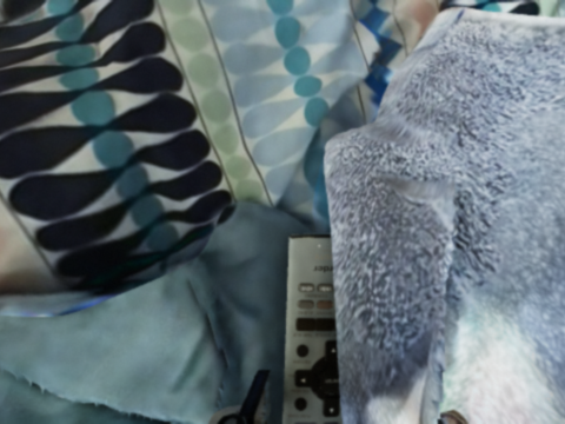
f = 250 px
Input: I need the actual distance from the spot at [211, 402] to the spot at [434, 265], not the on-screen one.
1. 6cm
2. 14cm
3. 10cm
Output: 2
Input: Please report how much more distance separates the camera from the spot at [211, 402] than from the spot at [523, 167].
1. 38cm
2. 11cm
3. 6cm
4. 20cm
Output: 3
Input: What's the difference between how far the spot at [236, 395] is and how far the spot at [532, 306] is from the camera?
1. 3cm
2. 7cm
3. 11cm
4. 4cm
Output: 2
